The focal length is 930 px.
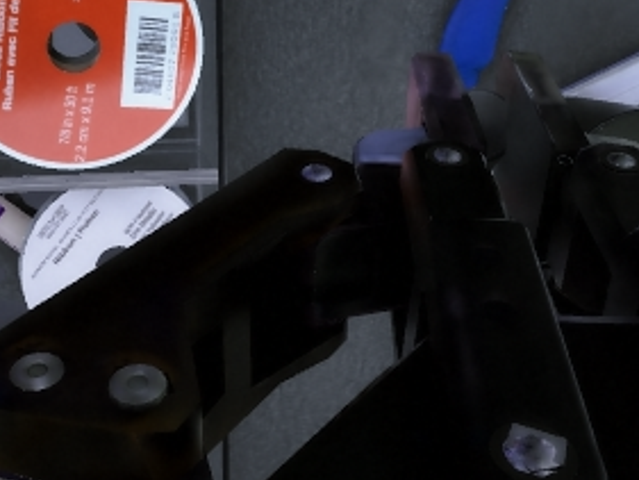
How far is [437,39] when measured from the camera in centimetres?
42.5

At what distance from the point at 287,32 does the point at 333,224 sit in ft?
1.005

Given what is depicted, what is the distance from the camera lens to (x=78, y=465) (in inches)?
3.37

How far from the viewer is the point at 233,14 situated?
15.85 inches

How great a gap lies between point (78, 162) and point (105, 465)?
11.63 inches

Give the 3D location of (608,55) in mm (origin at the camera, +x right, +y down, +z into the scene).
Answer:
(139, -89, 443)

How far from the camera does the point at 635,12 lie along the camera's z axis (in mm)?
439

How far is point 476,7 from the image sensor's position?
1.364ft

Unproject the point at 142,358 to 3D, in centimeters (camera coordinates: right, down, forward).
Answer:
(-1.7, 1.1, 9.0)

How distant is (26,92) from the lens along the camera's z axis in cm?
34.7

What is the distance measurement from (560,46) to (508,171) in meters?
0.299

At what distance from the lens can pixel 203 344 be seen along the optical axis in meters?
0.112

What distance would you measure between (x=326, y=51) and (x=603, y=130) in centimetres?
12.7

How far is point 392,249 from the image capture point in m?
0.125

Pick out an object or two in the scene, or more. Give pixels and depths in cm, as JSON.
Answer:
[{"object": "orange-red ribbon spool", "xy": [1, 5], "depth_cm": 33.0}]
